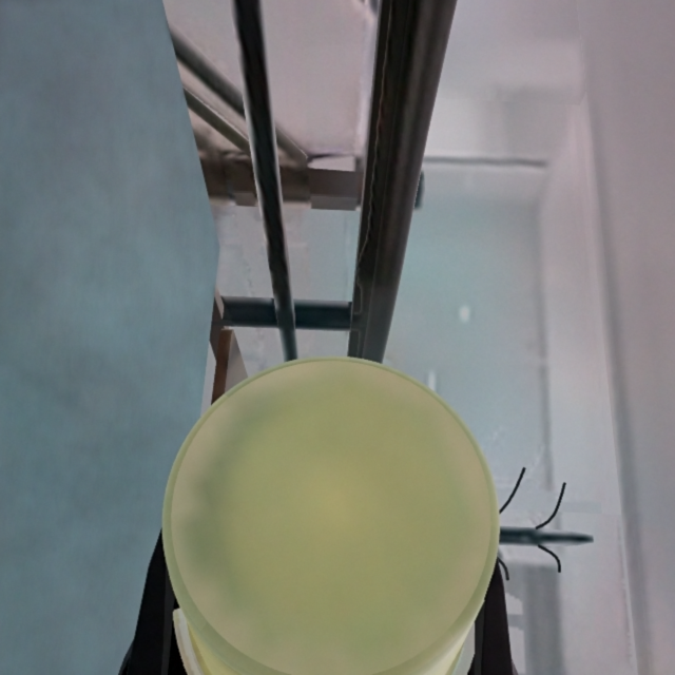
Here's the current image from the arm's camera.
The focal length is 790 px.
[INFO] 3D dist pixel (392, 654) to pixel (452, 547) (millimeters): 16
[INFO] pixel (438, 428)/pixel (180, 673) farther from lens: pixel (180, 673)
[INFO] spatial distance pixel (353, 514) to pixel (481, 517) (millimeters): 18
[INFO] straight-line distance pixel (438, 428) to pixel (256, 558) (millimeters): 32
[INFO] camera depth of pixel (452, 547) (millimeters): 107
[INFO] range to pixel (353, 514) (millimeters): 109
